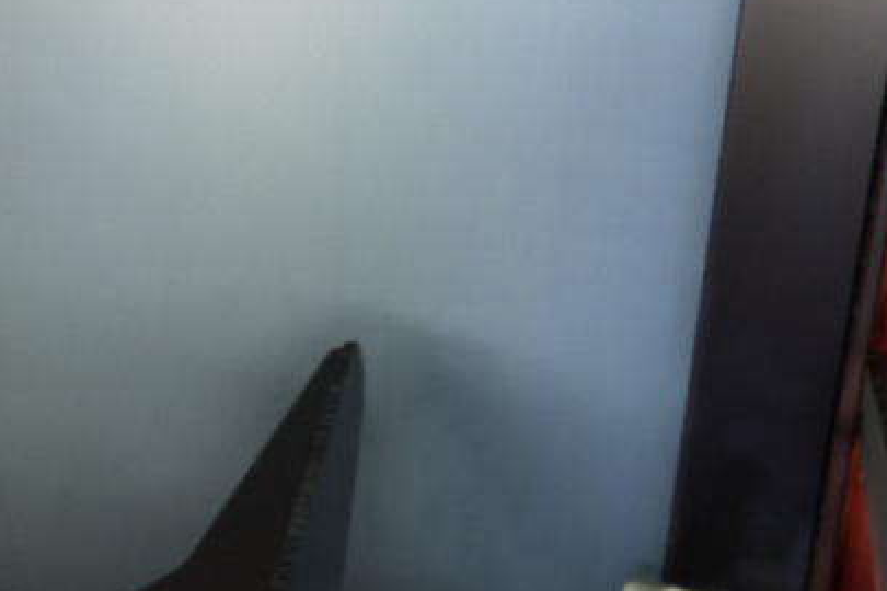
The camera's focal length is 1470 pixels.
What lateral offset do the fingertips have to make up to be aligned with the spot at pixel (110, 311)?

Roughly 50mm left for the spot at pixel (110, 311).

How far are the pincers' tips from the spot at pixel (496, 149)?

Estimated at 22mm.

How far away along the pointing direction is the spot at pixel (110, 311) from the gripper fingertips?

The spot at pixel (110, 311): 12mm.

